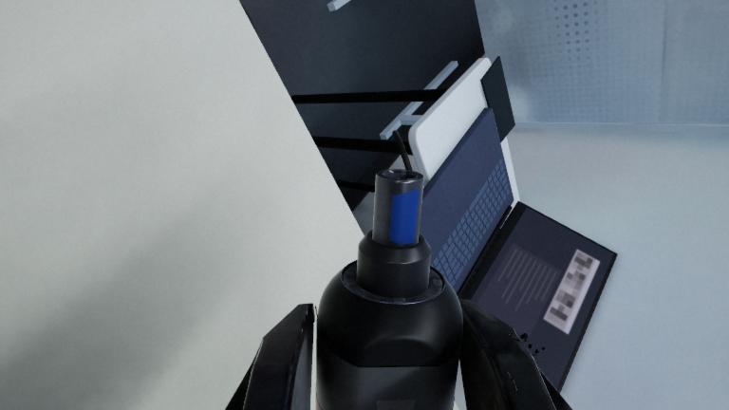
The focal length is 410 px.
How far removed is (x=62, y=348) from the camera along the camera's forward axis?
0.189 metres

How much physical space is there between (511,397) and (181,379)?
0.219m

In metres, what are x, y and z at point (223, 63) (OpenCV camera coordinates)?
(-0.076, -0.077, 0.224)

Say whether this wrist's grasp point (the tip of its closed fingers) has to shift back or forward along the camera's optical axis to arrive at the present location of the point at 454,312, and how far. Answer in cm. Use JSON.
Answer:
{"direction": "back", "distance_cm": 1.7}

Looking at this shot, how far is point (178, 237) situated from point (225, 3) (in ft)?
0.418

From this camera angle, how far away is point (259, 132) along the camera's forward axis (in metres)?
0.247

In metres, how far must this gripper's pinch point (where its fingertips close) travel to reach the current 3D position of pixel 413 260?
0.025

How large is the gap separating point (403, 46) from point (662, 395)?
128.1 cm

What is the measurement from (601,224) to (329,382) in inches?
39.60

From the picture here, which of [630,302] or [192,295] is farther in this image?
[630,302]

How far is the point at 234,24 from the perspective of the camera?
0.741ft

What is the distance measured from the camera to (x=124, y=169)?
0.196 metres

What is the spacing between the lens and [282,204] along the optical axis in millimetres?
268

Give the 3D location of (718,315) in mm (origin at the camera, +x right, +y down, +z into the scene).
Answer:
(608, 190, 711)

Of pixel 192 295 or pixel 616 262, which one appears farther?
pixel 616 262

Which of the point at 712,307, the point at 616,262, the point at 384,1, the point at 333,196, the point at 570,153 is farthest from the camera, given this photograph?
the point at 384,1

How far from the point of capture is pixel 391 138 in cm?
154.8

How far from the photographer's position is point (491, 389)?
0.251ft

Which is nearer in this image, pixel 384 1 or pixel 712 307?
pixel 712 307

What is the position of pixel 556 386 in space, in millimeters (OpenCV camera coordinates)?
(329, 311, 708)

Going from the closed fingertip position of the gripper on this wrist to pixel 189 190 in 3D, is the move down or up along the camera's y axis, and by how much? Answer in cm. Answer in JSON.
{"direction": "up", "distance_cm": 3.3}

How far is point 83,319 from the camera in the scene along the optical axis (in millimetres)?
193

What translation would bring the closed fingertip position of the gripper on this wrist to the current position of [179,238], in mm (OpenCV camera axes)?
(-104, -7, 114)

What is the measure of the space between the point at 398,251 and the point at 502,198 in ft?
2.778

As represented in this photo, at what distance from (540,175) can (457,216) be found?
498 mm

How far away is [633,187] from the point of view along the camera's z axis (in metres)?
0.977

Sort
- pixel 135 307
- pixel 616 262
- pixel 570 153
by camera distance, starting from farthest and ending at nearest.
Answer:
pixel 570 153
pixel 616 262
pixel 135 307
